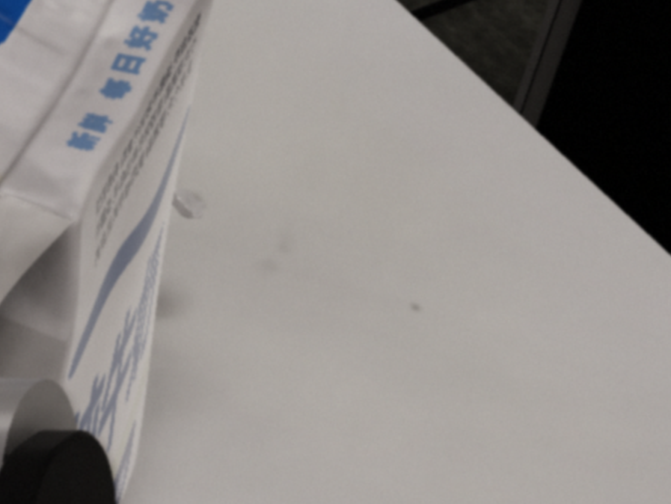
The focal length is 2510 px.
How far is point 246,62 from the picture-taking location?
0.486m

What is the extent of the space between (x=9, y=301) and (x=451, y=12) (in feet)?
5.105

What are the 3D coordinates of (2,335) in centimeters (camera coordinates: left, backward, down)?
(3.9, -29.5, 1.0)

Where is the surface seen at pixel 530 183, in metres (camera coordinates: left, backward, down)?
(-0.037, -0.478, -0.013)

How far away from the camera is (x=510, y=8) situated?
1854 mm

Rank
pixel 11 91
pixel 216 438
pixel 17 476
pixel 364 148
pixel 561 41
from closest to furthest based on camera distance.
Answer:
pixel 17 476 < pixel 11 91 < pixel 216 438 < pixel 364 148 < pixel 561 41

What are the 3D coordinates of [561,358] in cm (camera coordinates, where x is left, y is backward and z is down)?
(-4.0, -44.4, 1.9)

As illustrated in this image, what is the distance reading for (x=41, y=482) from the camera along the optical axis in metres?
0.230

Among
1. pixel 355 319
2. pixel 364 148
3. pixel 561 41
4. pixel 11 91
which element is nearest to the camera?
pixel 11 91

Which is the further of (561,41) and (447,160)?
(561,41)

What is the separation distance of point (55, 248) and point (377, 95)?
21.0 centimetres

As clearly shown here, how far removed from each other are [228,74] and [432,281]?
0.206 feet

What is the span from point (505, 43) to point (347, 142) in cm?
135.7

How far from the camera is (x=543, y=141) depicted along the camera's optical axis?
0.489 m

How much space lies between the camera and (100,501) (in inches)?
9.65

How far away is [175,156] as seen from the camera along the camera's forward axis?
1.116 feet

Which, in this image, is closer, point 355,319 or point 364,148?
point 355,319

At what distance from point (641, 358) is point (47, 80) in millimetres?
173

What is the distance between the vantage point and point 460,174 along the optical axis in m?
0.476

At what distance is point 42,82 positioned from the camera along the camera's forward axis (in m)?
0.305

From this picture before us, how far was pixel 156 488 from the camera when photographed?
0.399m

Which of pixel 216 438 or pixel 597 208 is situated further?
pixel 597 208
